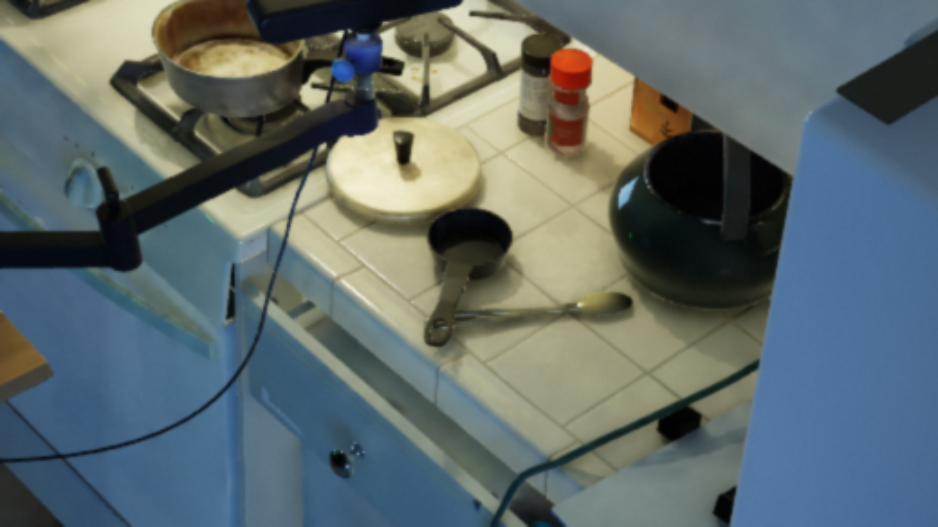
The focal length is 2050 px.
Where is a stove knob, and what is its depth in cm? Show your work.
Pixel: (80, 177)
Opposite edges: (82, 158), (82, 205)
Size in pixels = 205 − 158 = 47 px
Physical size ≈ 5.3 cm
Depth = focal length × physical size / size in pixels = 2050 × 5.3 / 47 = 231.2 cm
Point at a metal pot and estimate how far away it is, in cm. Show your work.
Pixel: (222, 35)
Opposite edges: (164, 9), (293, 99)
Size in pixels = √((293 − 164)² + (99 − 9)²) = 157 px
Physical size ≈ 17.6 cm
Depth = focal length × physical size / size in pixels = 2050 × 17.6 / 157 = 229.8 cm
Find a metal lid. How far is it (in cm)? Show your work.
Pixel: (421, 181)
Opposite edges: (324, 171), (481, 171)
Size in pixels = 481 − 324 = 157 px
Physical size ≈ 16.2 cm
Depth = focal length × physical size / size in pixels = 2050 × 16.2 / 157 = 211.5 cm
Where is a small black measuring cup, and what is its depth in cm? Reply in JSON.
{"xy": [471, 257], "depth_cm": 205.7}
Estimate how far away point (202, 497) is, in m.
2.363
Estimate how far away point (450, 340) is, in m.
1.972
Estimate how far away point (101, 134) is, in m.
2.191
